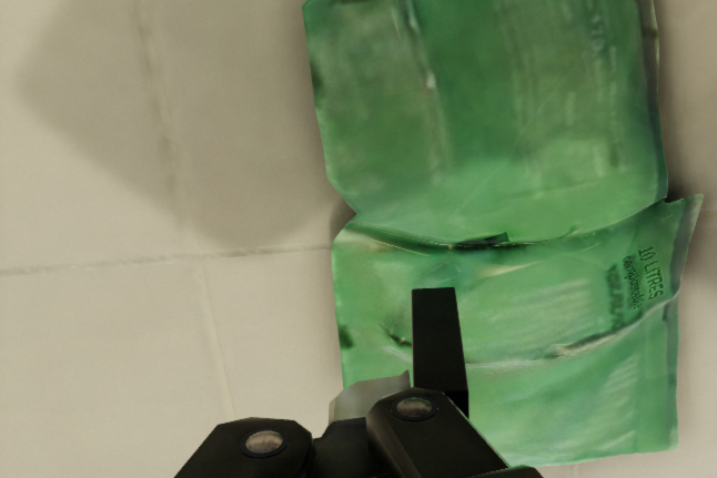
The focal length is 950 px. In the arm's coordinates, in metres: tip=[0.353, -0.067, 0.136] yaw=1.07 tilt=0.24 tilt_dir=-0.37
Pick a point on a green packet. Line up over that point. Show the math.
Green packet: at (573, 332)
Spot straight below the gripper: (532, 136)
Error right in the image ~ 0.013 m
Error up in the image ~ -0.061 m
Image right, in the arm's axes = (cos(yaw), sin(yaw)) = (cos(1.07), sin(1.07)) = (0.480, 0.877)
Image up, in the arm's axes = (-sin(yaw), cos(yaw)) = (-0.877, 0.480)
Move = error right * image right + error up * image up = 0.013 * (0.480, 0.877) + (-0.061) * (-0.877, 0.480) = (0.060, -0.018) m
New position = tip + move = (0.353, -0.067) + (0.060, -0.018) = (0.413, -0.085) m
Length of the move = sqrt(0.060**2 + (-0.018)**2) = 0.063 m
Lined up already (within 0.02 m)? 0.063 >= 0.02, so no
